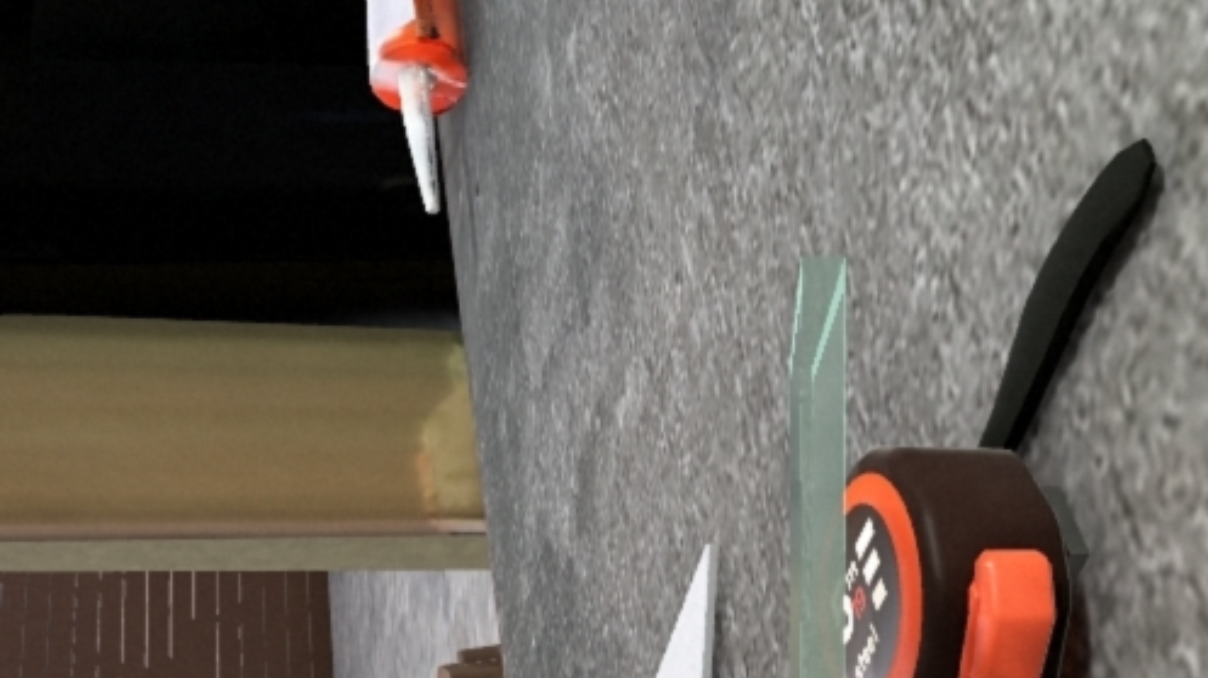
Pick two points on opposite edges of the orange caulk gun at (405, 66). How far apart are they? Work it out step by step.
Real size ≈ 5.5 cm
Edges: (369, 68), (466, 63)
Size in pixels = √((466 - 369)² + (68 - 63)²) = 97 px
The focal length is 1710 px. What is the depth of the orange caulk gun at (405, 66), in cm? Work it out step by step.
Depth = focal length · real size / size in pixels = 1710 · 5.5 / 97 = 97.0 cm
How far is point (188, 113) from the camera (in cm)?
184.9
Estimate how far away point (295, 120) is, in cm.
188.4
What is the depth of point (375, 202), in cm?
199.8
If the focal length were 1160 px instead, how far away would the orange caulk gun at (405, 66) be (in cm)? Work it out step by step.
Depth = focal length · real size / size in pixels = 1160 · 5.5 / 97 = 65.8 cm
